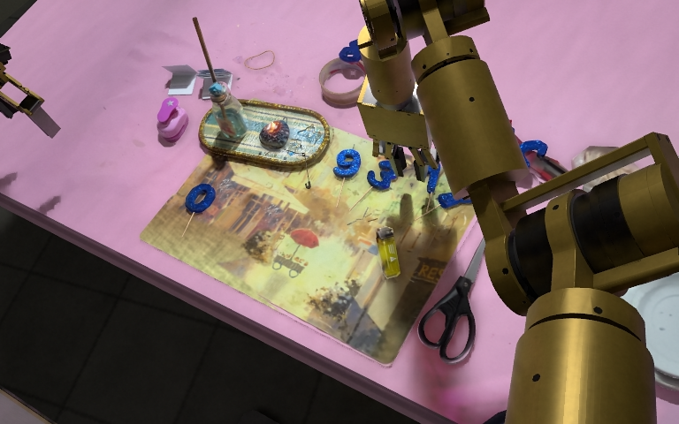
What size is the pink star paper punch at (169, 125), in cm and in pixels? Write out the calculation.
Physical size ~ 7.3 cm
Endpoints: (164, 140), (179, 102)
Size in pixels = sqrt((179 - 164)**2 + (140 - 102)**2) = 41 px
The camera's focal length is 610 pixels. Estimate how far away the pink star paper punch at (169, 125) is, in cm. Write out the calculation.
Depth = focal length * physical size / size in pixels = 610 * 7.3 / 41 = 108.6 cm
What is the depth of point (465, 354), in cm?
82.5
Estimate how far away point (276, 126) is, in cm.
103.9
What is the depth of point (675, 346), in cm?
77.7
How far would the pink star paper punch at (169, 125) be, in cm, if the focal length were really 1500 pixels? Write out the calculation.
Depth = focal length * physical size / size in pixels = 1500 * 7.3 / 41 = 267.1 cm
